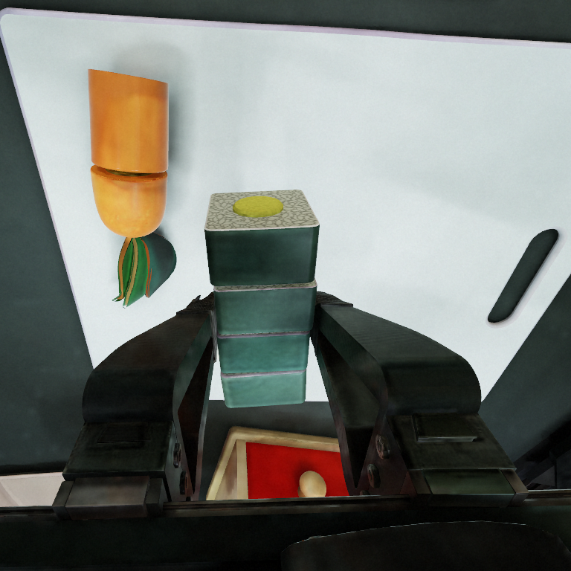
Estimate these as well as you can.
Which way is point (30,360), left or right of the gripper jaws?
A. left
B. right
A. left
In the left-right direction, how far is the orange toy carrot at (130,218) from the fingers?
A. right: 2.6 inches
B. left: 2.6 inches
B. left: 2.6 inches
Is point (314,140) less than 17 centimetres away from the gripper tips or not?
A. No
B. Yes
B. Yes
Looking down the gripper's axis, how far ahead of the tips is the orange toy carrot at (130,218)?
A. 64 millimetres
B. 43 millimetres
B. 43 millimetres
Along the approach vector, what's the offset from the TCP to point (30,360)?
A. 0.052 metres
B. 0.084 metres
B. 0.084 metres
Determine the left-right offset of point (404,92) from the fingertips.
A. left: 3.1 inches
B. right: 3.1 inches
B. right: 3.1 inches
